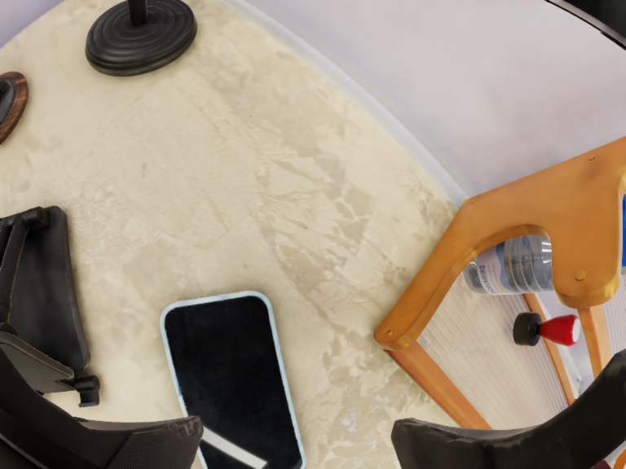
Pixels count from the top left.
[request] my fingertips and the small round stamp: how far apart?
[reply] 10.7 inches
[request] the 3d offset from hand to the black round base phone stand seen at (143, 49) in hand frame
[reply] left: 5.4 inches / up: 8.5 inches / forward: 4.8 inches
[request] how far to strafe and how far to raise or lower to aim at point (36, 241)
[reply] left: 7.5 inches / up: 2.8 inches
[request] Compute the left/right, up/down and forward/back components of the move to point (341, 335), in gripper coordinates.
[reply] right: 1.1 inches / down: 0.8 inches / forward: 3.9 inches
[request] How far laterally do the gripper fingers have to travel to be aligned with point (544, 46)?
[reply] right: 7.2 inches
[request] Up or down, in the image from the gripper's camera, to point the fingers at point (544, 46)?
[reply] up
